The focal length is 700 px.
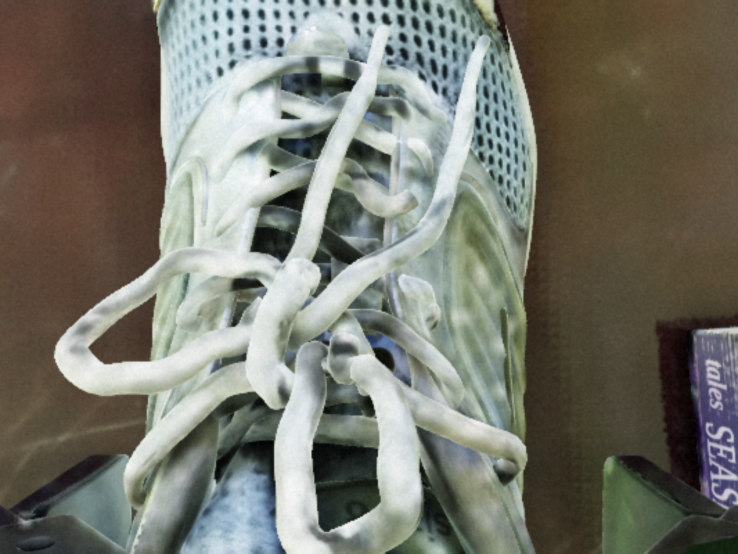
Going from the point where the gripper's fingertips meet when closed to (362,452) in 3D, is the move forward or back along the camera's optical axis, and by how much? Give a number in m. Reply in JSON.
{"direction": "back", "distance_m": 0.026}

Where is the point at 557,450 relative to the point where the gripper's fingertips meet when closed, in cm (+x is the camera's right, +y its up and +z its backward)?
(5.9, -1.3, -7.7)

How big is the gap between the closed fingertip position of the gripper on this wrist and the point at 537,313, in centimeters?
9.9

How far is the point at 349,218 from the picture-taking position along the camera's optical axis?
0.14 metres

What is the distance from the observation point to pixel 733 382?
20.0 cm

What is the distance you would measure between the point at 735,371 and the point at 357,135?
0.13 meters

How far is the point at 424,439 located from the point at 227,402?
0.03m

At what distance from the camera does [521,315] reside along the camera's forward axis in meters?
0.17

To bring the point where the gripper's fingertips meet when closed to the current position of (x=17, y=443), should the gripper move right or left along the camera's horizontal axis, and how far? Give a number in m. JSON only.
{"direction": "left", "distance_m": 0.108}

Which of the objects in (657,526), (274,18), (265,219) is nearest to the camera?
(657,526)

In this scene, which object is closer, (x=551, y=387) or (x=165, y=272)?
(x=165, y=272)

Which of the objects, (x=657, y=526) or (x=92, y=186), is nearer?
(x=657, y=526)

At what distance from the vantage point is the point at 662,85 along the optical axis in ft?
0.73

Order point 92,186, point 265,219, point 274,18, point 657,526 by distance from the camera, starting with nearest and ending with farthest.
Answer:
point 657,526 < point 265,219 < point 274,18 < point 92,186

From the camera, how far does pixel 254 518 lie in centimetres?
10.1

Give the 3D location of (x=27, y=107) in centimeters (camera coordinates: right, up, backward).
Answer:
(-10.6, 5.3, -21.5)

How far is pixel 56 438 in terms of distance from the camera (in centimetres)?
21.4

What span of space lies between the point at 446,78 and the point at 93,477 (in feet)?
0.38

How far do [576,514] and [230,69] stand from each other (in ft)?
0.55

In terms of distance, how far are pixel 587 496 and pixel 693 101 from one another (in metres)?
0.13

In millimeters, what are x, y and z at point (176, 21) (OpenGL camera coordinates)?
(-47, 62, -169)

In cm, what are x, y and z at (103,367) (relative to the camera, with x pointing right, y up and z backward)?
(-4.2, -1.4, -10.9)

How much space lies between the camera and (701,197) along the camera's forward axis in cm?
22.1

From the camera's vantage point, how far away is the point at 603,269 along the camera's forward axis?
8.66 inches

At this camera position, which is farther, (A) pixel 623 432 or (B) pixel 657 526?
(A) pixel 623 432

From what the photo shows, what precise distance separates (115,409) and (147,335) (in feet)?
0.08

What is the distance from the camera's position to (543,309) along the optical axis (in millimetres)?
219
